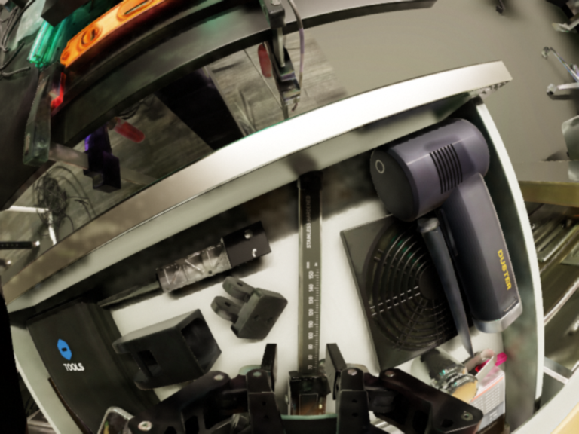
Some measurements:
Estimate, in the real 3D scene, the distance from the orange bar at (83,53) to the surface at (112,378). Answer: It comes to 298 mm.
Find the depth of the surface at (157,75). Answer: 183 mm or so.
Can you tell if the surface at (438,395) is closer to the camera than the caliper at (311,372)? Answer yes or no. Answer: yes
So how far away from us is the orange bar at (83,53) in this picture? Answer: About 155 mm from the camera.
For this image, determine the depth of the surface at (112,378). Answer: It's roughly 166 mm from the lens.
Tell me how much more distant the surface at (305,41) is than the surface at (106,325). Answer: 835 mm behind.
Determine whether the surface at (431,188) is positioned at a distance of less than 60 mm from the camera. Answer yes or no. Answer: no
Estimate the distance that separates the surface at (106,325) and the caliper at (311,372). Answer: roughly 185 mm
